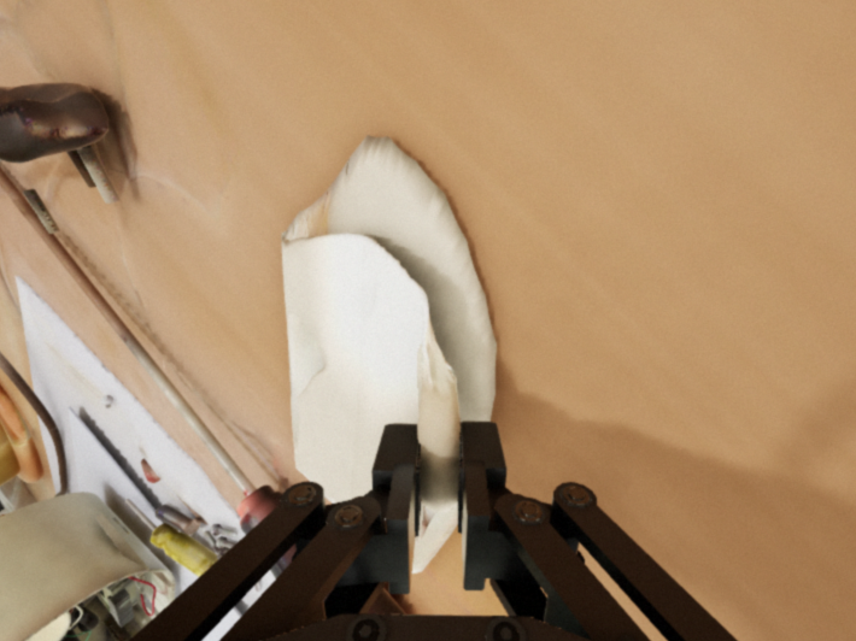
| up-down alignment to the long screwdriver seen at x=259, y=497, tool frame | down by 2.9 inches |
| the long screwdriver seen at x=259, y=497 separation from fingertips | 4.9 inches |
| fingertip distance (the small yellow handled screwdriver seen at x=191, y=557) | 10.4 inches |
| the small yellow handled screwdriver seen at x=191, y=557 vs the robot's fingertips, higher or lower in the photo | lower |
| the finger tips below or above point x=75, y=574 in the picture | above |
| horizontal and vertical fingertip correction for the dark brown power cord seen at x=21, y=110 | left by 5.3 inches, up by 3.1 inches |
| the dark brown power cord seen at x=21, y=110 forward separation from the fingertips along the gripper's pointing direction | 2.6 inches |
